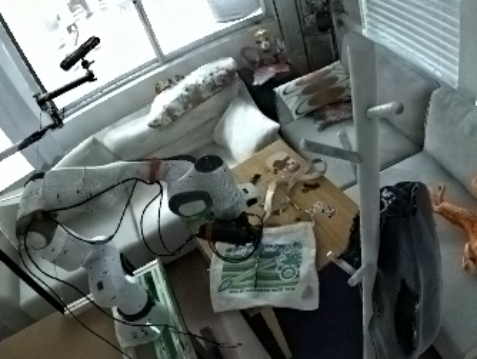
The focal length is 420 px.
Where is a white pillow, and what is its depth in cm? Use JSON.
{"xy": [243, 138], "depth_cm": 243.0}
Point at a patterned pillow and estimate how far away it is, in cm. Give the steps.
Pixel: (174, 96)
Opposite edges: (147, 120), (235, 62)
Size in the image = √((235 − 147)² + (120 − 62)²) = 105 px
Physical size ≈ 68.0 cm
Distance from the camera = focal length × physical size ÷ size in the image = 420 × 68.0 ÷ 105 = 272.0 cm
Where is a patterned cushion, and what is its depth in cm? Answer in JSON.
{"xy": [313, 89], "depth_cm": 254.4}
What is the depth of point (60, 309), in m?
1.580
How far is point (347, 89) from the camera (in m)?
2.563
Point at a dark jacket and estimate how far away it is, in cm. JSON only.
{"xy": [394, 311], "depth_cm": 83.5}
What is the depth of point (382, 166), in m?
2.207
